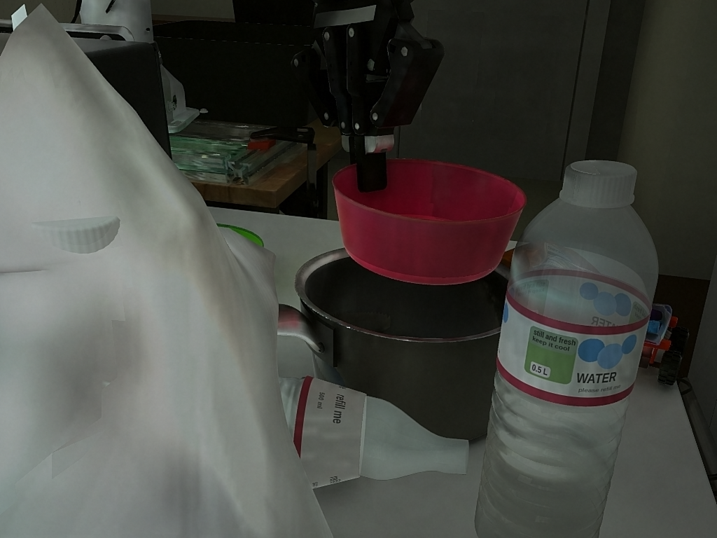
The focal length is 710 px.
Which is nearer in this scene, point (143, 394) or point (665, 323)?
point (143, 394)

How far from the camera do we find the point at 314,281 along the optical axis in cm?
49.4

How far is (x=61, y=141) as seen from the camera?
0.735 ft

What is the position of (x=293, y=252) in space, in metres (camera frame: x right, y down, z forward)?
(-0.068, -0.017, 0.732)

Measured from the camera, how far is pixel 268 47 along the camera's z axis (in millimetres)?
1387

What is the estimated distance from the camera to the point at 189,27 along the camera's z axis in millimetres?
1784

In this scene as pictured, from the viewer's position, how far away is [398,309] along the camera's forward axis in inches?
21.68

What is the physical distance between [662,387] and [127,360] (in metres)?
0.422

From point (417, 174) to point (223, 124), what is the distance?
2.934 ft

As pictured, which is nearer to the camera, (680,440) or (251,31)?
(680,440)

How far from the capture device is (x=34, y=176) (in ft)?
0.714

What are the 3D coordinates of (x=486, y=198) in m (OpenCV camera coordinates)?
(0.087, -0.048, 0.476)

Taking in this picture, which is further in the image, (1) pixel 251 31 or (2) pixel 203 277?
(1) pixel 251 31

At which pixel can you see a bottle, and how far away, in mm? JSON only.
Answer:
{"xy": [585, 242], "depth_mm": 283}

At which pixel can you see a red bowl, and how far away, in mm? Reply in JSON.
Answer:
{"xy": [423, 204], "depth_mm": 497}

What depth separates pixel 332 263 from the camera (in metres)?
0.513

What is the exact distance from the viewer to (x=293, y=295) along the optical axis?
2.086 feet

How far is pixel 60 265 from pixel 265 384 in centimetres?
9.6

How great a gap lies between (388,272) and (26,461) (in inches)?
9.66
